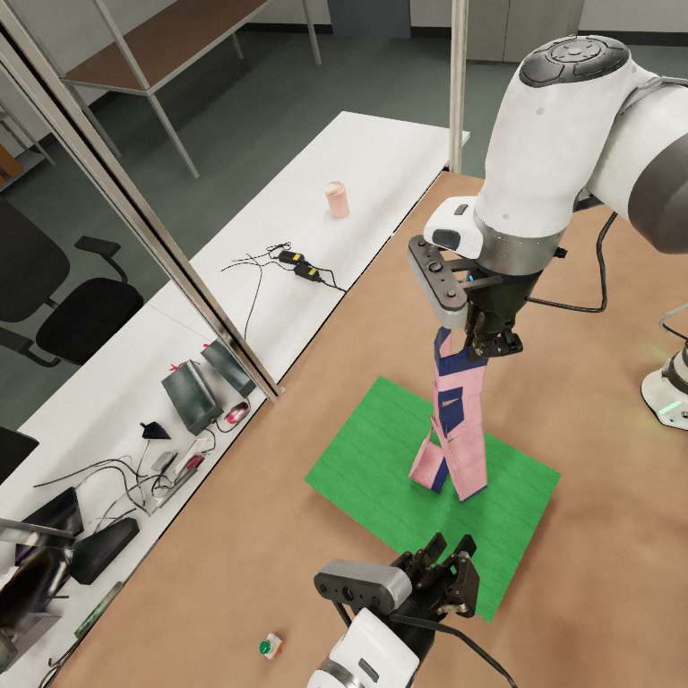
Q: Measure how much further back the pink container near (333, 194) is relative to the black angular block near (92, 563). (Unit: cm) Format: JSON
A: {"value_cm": 52.2}
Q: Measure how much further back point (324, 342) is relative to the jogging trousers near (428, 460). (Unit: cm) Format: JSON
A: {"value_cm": 37.8}
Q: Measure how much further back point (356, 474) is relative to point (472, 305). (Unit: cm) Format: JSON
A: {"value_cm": 53.5}
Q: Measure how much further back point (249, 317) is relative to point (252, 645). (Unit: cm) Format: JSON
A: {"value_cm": 55.7}
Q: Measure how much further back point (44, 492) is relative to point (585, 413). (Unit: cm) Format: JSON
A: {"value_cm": 19.4}
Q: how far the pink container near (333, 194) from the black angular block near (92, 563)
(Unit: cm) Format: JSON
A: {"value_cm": 144.1}
